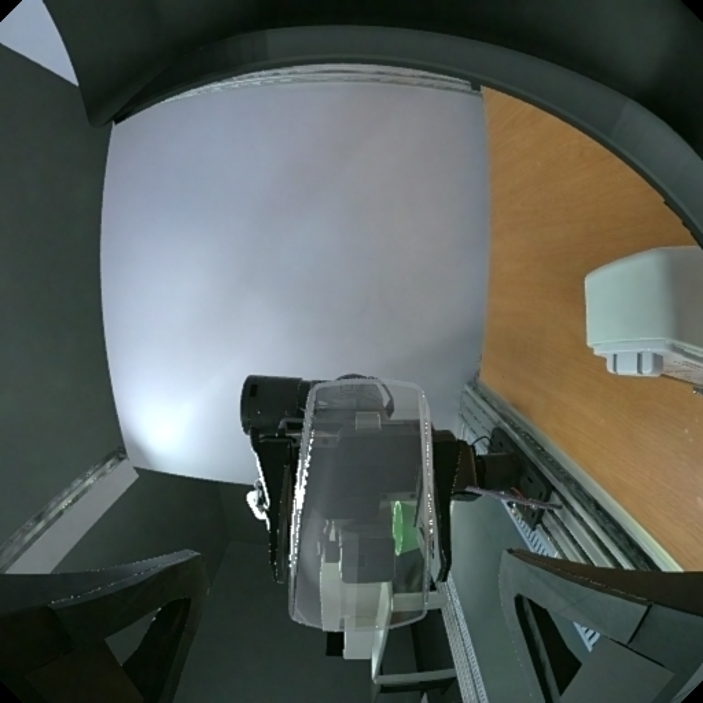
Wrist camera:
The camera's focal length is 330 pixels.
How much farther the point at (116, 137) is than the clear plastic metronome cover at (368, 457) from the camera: 508 millimetres.
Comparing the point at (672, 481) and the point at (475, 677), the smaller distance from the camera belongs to the point at (672, 481).
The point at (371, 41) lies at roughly 12 millimetres from the camera.
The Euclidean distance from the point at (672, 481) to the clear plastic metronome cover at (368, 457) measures 285 millimetres.
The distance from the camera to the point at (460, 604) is 597 millimetres.
